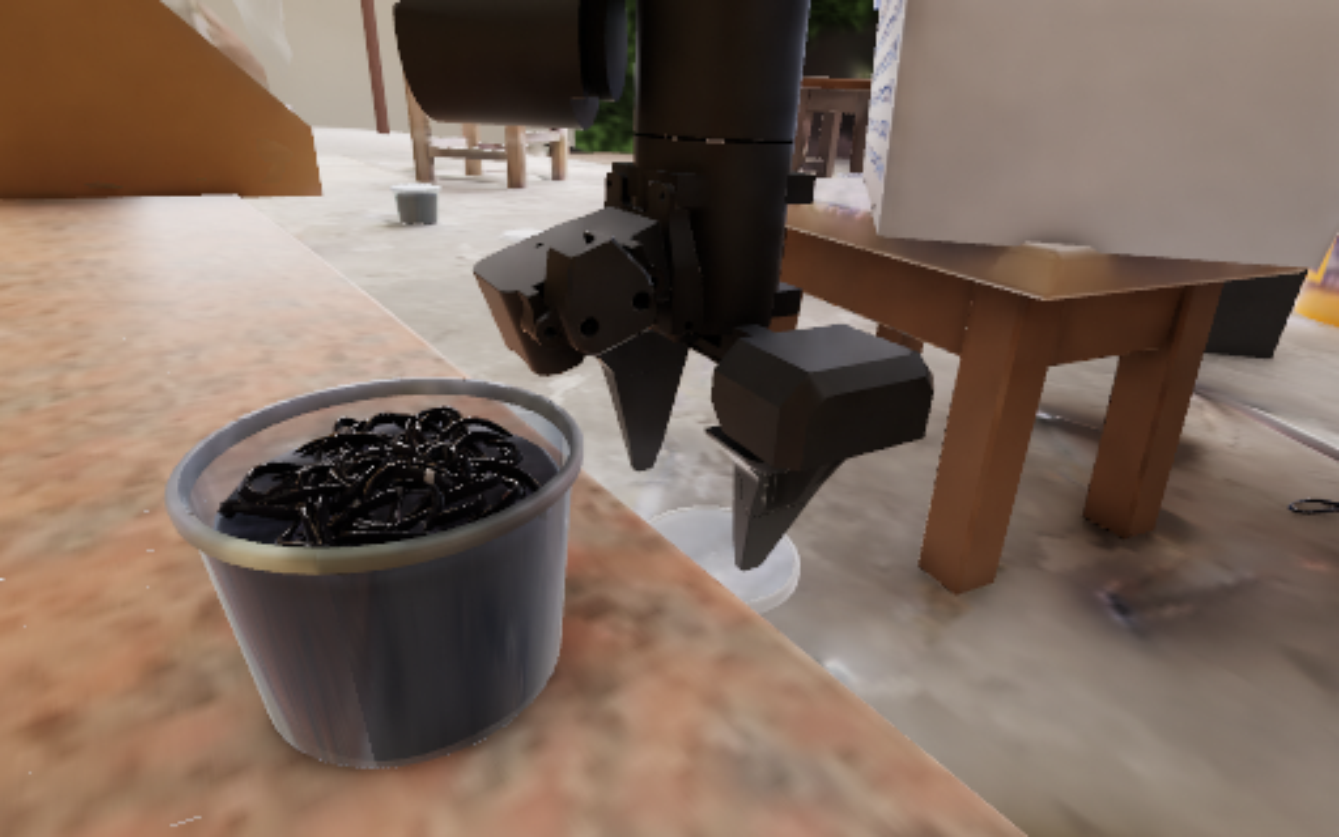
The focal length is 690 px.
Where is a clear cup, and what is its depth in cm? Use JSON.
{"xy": [417, 683], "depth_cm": 12.7}
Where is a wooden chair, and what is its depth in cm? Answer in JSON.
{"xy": [558, 155], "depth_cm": 190.9}
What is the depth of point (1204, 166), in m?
0.222
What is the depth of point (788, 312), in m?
0.261
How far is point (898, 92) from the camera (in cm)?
23.3
